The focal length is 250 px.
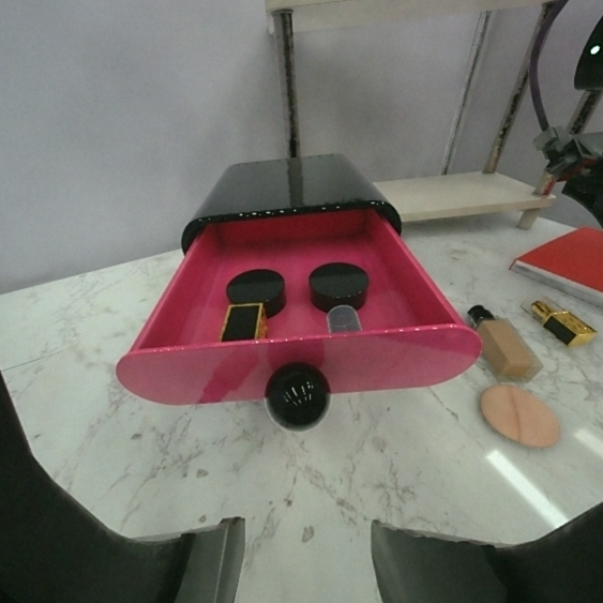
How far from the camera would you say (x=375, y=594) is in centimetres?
17.1

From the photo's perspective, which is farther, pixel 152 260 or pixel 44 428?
pixel 152 260

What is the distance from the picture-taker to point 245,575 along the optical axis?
18.1 centimetres

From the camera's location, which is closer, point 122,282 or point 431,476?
point 431,476

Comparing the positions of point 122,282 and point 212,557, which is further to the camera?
point 122,282

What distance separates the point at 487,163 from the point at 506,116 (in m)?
0.088

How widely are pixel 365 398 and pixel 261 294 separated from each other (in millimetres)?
175

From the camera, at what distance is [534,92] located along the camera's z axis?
10.76 inches

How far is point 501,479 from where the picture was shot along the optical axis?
215mm

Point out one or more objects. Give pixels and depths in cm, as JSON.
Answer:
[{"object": "peach round powder puff", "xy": [498, 404], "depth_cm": 25.2}, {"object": "beige foundation bottle", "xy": [516, 368], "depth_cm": 26.1}, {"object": "makeup organizer box", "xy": [415, 341], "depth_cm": 11.6}]

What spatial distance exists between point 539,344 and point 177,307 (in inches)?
15.86

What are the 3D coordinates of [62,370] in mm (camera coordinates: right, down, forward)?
(-321, 91, 331)

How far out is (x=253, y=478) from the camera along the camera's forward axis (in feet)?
0.740

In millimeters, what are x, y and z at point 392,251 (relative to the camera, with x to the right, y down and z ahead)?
(72, -41, 205)

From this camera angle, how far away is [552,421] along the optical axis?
23.8 centimetres

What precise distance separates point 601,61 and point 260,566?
0.492 m

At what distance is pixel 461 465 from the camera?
0.224 metres

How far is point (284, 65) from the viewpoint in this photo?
33.5 cm
